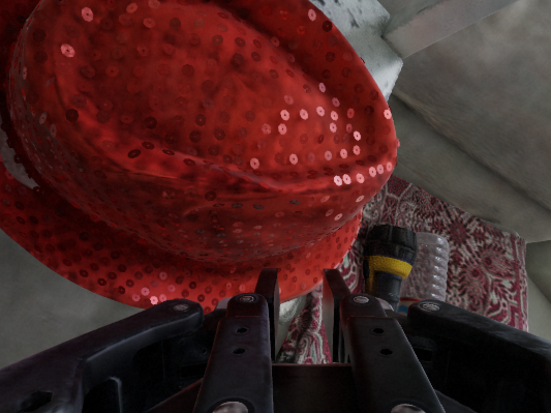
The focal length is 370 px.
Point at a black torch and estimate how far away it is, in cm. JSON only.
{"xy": [397, 243], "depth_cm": 47.2}
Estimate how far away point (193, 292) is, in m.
0.232
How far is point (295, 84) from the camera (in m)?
0.174
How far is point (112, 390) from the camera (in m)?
0.085
